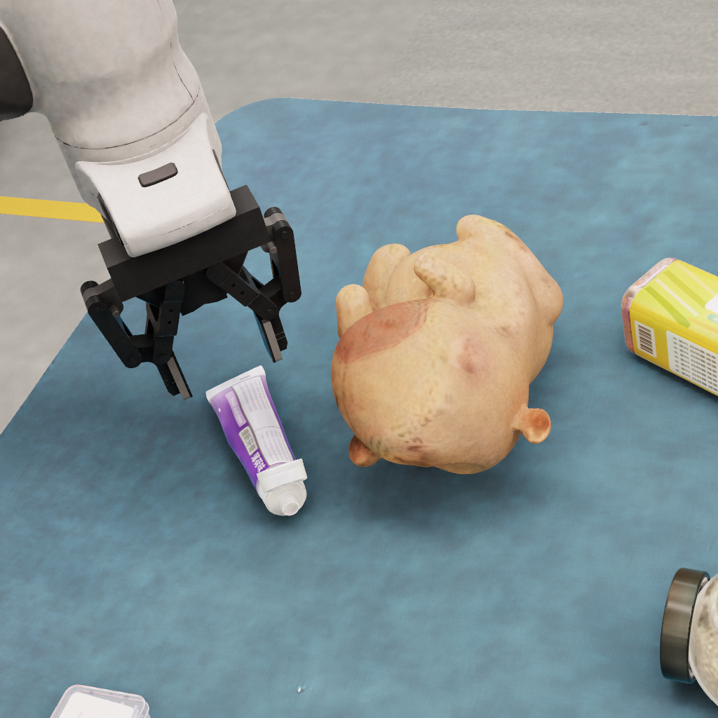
Of the tan capybara plush near [428, 350] and the toothpaste tube near [240, 424], the lower depth value goes to the tan capybara plush.
Point [351, 691] is at a depth of 0.850 metres.
Comparing point [161, 164] with point [28, 479], the object at greater depth is point [28, 479].
Depth-wise, of point [109, 484] and point [378, 653], the nearer is point [378, 653].
